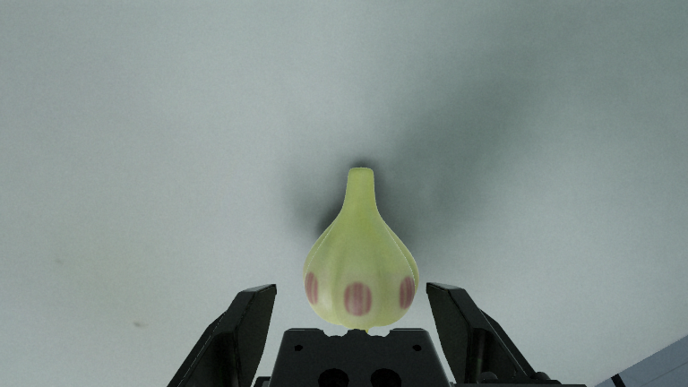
Operator: Does the spot at (329, 287) fall at a range of less than 0.3 m from the camera? Yes or no?
Robot: Yes
Operator: Does the yellow-green garlic bulb near (373, 270) fall at a range of less than 0.2 m from the camera? Yes or no?
Robot: Yes
Operator: Does the spot at (320, 294) fall at a range of less than 0.3 m from the camera? Yes or no?
Robot: Yes
Operator: Does the spot at (401, 264) fall at a range of less than 0.3 m from the camera? Yes or no?
Robot: Yes
Operator: Does the spot at (348, 225) fall at a range of less than 0.07 m from the camera? Yes or no?
Robot: No
Operator: Does the spot at (554, 385) fall at a range of less than 0.03 m from the camera? Yes or no?
Robot: No
Operator: Give the depth of the spot at (326, 251) relative to the camera. Reply in plain English.
Robot: Around 0.142 m.
Operator: What distance is the spot at (489, 343) from the camera at? Reply in plain English.
Robot: I'd estimate 0.097 m.
